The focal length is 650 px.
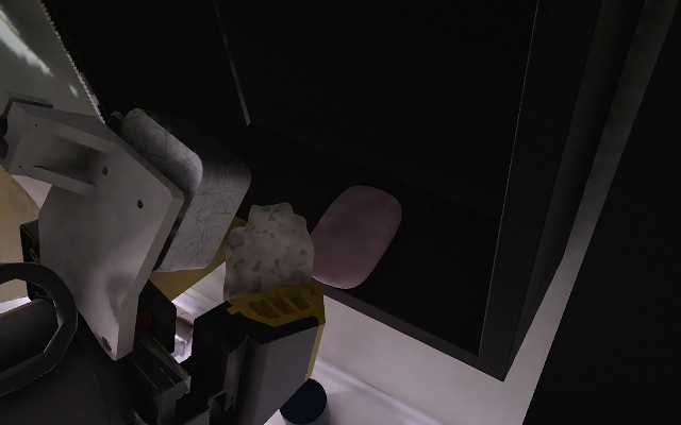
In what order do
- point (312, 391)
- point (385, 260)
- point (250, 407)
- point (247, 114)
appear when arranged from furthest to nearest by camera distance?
1. point (312, 391)
2. point (247, 114)
3. point (385, 260)
4. point (250, 407)

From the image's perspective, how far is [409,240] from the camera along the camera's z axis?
1.280ft

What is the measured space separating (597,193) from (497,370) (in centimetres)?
10.6

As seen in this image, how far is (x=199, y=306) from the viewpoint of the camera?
818mm

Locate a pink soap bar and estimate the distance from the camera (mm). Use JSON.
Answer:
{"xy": [367, 233], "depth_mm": 379}

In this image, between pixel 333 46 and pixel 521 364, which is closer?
pixel 333 46

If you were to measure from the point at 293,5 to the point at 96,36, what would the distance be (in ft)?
0.338

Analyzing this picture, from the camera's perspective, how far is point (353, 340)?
667 millimetres

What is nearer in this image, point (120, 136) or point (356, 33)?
point (120, 136)

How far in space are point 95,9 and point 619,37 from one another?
0.786 feet

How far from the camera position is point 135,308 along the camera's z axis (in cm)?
20.7

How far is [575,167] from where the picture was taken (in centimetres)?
25.6

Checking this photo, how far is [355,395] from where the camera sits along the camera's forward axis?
0.742 metres

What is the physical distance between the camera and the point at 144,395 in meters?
0.233

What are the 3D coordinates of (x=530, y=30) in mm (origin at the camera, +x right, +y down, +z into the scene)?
(83, -80, 286)

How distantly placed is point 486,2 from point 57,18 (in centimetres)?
19.8

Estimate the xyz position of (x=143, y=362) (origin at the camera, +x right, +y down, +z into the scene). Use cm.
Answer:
(-6.6, 5.1, 21.9)

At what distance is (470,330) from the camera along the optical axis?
1.152 feet
